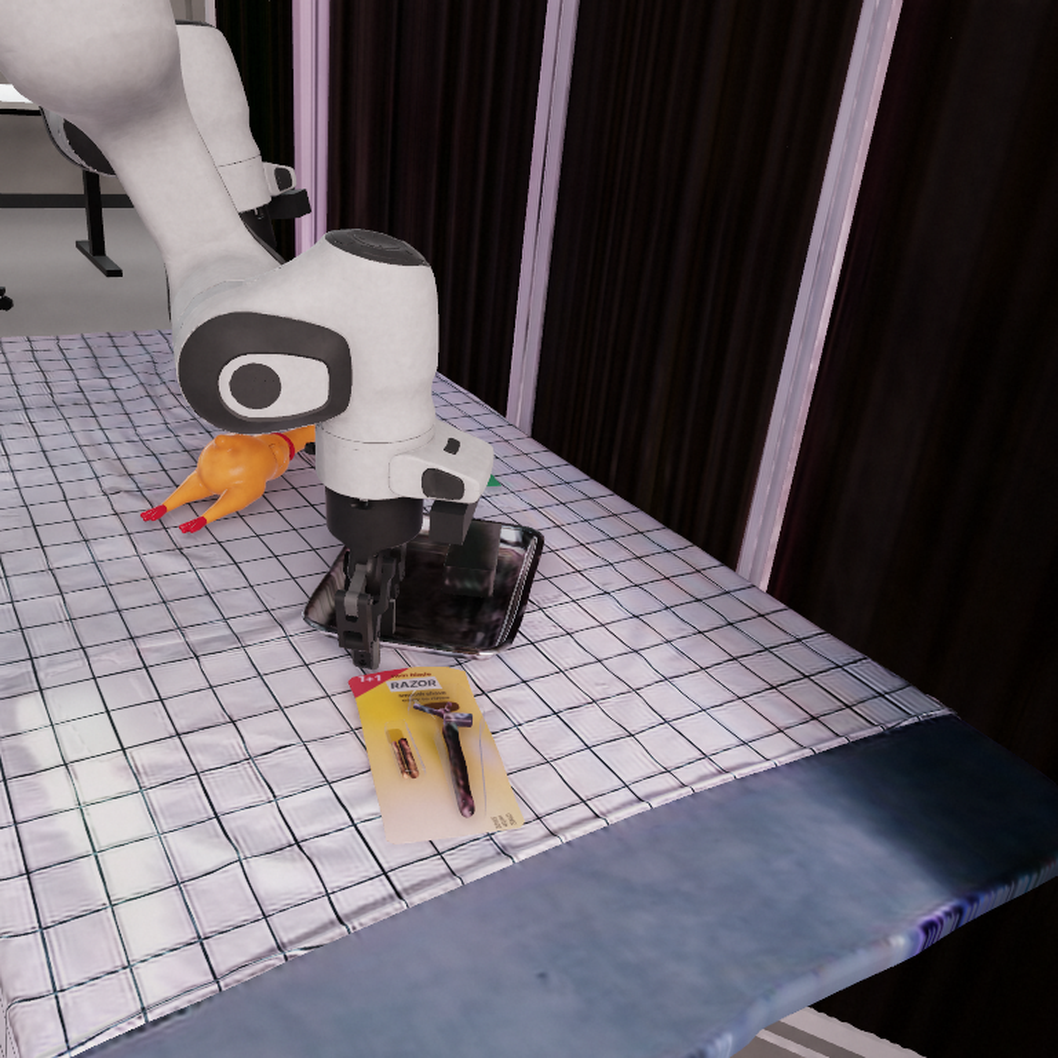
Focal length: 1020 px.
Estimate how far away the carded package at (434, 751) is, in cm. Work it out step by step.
Real size ≈ 9.5 cm
Endpoints: (370, 767), (492, 738)
Size in pixels = √((492 - 370)² + (767 - 738)²) = 125 px
Distance from the camera = focal length × real size / size in pixels = 1020 × 9.5 / 125 = 77.5 cm
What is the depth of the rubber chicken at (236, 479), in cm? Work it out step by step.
Real size ≈ 7.9 cm
Endpoints: (204, 447), (256, 500)
Size in pixels = √((256 - 204)² + (500 - 447)²) = 74 px
Distance from the camera = focal length × real size / size in pixels = 1020 × 7.9 / 74 = 108.9 cm
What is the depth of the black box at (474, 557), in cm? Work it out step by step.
Real size ≈ 4.9 cm
Endpoints: (446, 554), (497, 561)
Size in pixels = √((497 - 446)² + (561 - 554)²) = 51 px
Distance from the camera = focal length × real size / size in pixels = 1020 × 4.9 / 51 = 98.0 cm
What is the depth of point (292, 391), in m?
0.665
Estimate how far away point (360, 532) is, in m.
0.761
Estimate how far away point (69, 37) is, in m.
0.529
